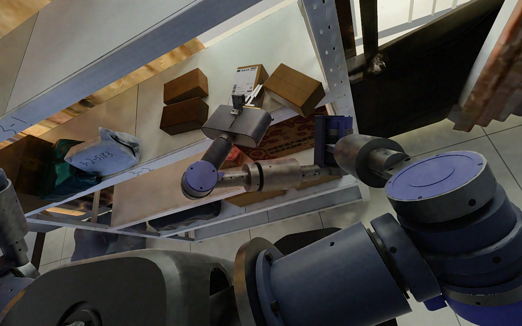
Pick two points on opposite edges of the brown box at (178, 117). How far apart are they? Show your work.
True span ≈ 16.0 cm
Edge pixels: (160, 122), (208, 111)
Apparent span = √((208 - 160)² + (122 - 111)²) = 49 px
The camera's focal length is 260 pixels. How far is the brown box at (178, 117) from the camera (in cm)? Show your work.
Depth = focal length × true span / apparent span = 260 × 16.0 / 49 = 84.9 cm
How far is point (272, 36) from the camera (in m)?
0.860
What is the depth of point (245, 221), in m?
2.083
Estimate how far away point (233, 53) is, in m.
0.907
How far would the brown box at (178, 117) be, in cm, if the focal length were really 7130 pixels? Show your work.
Depth = focal length × true span / apparent span = 7130 × 16.0 / 49 = 2328.2 cm
